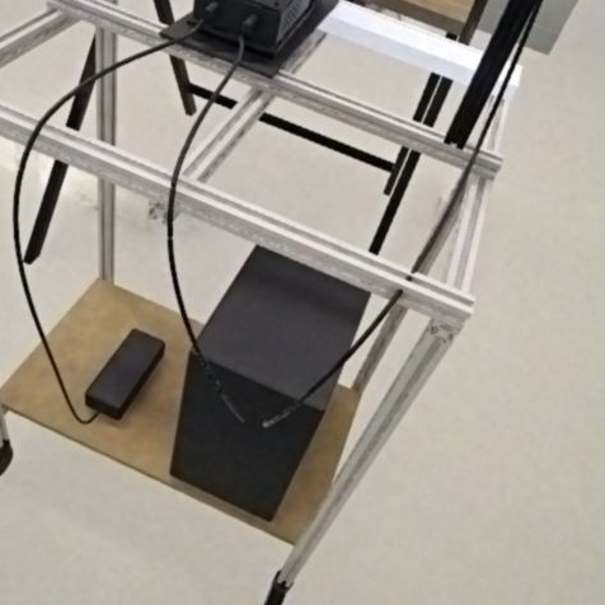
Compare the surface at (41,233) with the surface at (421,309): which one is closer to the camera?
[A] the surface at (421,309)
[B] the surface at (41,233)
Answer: A
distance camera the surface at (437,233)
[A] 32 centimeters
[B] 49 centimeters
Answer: B
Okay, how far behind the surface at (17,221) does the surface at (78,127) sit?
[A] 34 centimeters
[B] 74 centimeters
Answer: B
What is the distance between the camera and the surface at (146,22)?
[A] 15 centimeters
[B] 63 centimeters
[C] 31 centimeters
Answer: B
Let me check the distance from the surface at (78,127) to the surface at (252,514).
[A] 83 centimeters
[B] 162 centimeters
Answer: A
